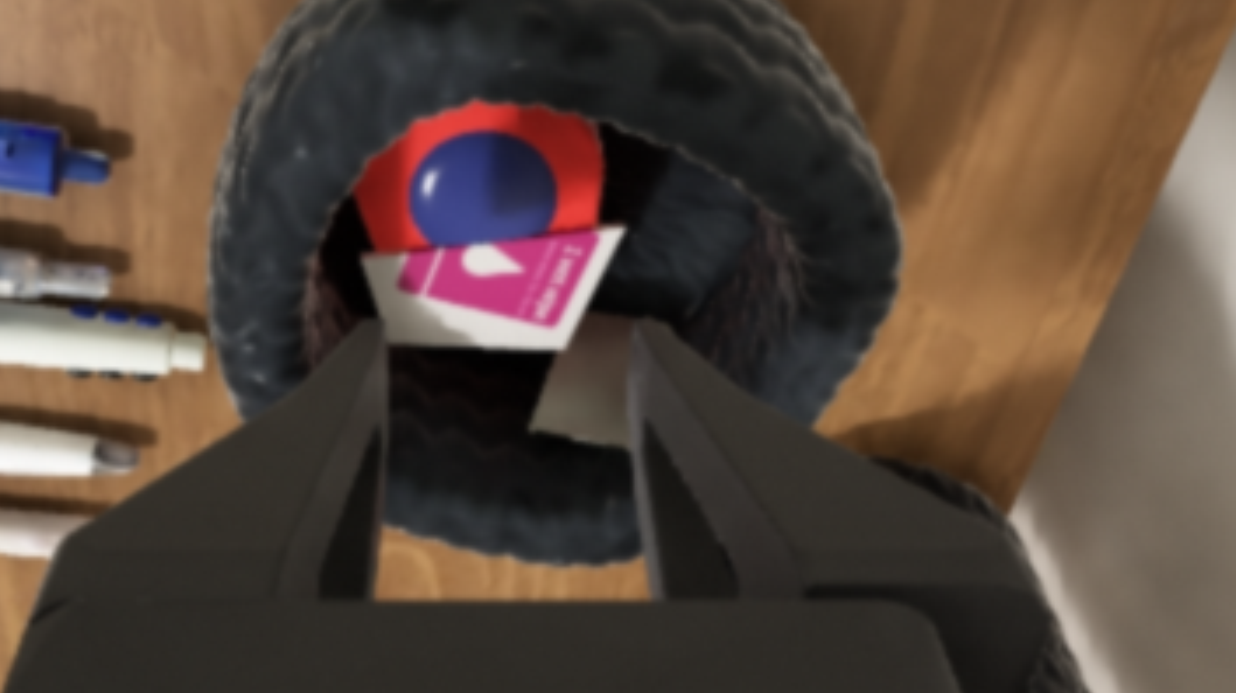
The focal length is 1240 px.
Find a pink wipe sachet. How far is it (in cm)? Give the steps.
Position in the image: (540, 302)
Edge pixels: (378, 311), (594, 284)
Apparent size = √((594 - 378)² + (311 - 284)²) = 218 px
Real size ≈ 3.6 cm
Distance = focal length × real size / apparent size = 1240 × 3.6 / 218 = 20.5 cm
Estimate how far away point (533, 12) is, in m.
0.157
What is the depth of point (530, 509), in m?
0.202
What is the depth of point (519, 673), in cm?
9.1
